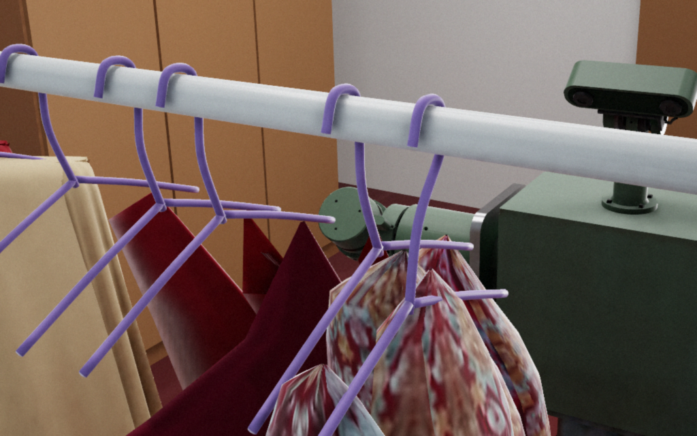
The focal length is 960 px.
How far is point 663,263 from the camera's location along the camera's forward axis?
1175mm

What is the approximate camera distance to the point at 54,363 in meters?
0.906

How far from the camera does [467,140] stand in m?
0.446

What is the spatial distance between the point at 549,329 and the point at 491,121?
0.890m

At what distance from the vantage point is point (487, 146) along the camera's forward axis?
44.1 centimetres

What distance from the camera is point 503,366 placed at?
68.8 centimetres

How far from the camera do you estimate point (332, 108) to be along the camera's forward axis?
48.1cm

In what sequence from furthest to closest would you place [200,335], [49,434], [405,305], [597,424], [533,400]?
[597,424], [49,434], [200,335], [533,400], [405,305]

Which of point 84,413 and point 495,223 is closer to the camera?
point 84,413

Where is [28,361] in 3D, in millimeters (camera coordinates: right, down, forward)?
(-291, 130, 873)

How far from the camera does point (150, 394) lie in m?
1.033

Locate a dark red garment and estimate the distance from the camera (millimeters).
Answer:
(199,298), 783 millimeters

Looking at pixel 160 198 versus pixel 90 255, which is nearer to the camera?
pixel 160 198

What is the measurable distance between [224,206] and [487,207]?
69.2cm

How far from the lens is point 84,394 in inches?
37.12

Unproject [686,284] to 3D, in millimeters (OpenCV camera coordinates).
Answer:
(411, 81, 1169)

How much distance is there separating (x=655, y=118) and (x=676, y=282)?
0.660 feet

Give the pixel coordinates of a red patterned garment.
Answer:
(405, 379)

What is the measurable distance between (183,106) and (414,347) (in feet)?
0.613
